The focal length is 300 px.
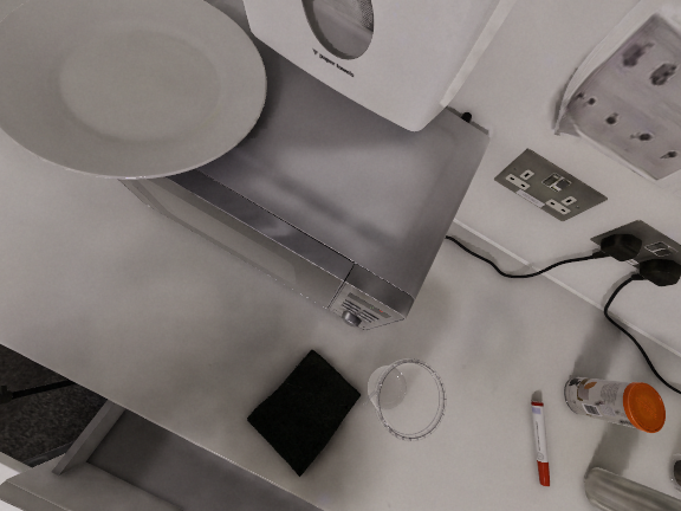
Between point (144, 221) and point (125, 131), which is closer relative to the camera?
point (125, 131)

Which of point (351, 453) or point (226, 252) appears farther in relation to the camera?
point (226, 252)

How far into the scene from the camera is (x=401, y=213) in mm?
342

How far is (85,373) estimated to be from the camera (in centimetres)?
49.7

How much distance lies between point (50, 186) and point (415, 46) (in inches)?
25.05

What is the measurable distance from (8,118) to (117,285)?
29.7cm

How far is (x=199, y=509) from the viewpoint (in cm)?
61.4

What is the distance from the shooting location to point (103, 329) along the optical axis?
0.516 meters

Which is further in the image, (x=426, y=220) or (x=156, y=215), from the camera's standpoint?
(x=156, y=215)

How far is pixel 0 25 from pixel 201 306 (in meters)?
0.379

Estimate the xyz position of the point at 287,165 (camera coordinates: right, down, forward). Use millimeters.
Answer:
(-53, -101, 344)

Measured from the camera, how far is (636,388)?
433 mm

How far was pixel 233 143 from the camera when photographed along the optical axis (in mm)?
316

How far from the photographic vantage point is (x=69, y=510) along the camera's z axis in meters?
0.505

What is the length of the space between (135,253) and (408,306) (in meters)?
0.480

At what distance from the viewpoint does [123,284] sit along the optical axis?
0.538 metres

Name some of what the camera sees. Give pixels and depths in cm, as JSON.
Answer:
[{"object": "double wall socket", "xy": [570, 195], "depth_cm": 42.5}, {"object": "white plate", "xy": [115, 86], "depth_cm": 33.8}, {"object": "clear plastic container", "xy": [400, 406], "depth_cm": 51.0}, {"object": "cylindrical container", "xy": [594, 396], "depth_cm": 48.5}]

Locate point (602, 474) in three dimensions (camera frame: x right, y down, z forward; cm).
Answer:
(48.3, 40.1, 48.5)
